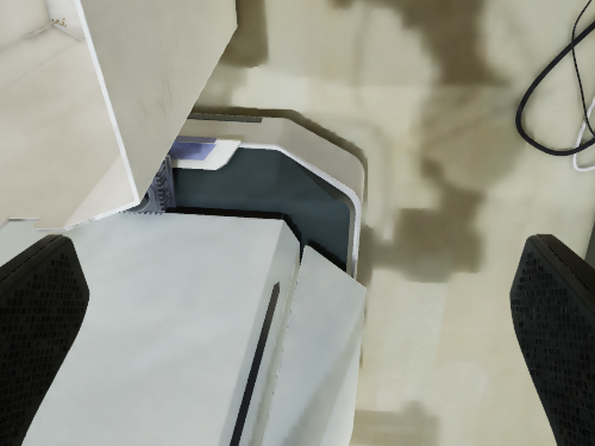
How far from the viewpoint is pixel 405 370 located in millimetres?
1082

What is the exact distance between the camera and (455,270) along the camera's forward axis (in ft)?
3.039

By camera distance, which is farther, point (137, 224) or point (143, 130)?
point (137, 224)

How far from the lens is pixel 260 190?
670mm

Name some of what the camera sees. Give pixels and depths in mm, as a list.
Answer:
- thick black cable (546, 150): 768 mm

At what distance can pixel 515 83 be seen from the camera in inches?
28.83

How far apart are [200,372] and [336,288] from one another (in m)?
0.236

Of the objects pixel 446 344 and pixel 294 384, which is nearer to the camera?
pixel 294 384

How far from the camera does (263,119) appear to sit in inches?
29.25

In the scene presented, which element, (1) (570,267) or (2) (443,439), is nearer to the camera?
(1) (570,267)

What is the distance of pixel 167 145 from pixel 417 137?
48.4 cm

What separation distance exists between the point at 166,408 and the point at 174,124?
24.1 cm

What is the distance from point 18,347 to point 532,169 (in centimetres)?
82.4

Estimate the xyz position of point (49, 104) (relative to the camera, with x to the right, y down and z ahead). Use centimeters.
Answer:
(-25.8, -12.4, 56.1)

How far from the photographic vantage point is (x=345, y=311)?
25.86 inches

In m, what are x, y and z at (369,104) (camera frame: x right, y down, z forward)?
(0.107, -0.177, 0.772)

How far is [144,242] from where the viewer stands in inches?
24.63

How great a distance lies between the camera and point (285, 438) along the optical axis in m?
0.488
